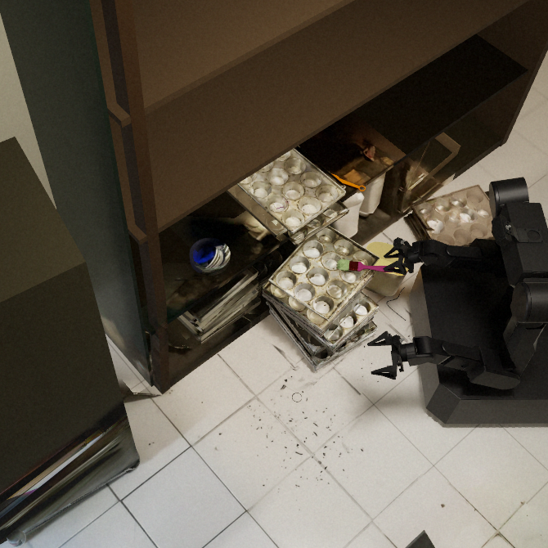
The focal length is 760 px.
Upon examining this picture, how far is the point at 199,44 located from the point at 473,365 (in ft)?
4.405

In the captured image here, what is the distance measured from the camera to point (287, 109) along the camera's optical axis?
2.287 m

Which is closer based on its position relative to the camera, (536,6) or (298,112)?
(298,112)

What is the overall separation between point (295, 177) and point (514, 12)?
123.2 cm

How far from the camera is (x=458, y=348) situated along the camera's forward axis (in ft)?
7.967

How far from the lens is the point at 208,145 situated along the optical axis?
2187 millimetres

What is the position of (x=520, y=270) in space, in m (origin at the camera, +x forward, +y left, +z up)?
(2.261, -0.729, 0.011)

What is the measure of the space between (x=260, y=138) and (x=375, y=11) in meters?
0.705

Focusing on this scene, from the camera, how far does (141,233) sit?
200.3 cm

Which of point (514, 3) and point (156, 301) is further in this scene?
point (514, 3)

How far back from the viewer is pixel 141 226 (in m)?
1.994

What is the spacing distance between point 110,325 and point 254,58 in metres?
1.065

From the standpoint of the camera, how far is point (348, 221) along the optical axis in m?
3.036

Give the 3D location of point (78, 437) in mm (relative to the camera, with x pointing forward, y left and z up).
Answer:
(2170, 557, -466)

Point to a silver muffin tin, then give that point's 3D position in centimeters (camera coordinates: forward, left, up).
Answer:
[301, 274], at (275.2, -9.9, -0.2)

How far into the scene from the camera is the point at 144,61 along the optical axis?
1.738 meters

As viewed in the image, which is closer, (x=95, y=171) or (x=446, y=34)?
(x=95, y=171)

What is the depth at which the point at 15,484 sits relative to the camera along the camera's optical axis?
215.8 cm
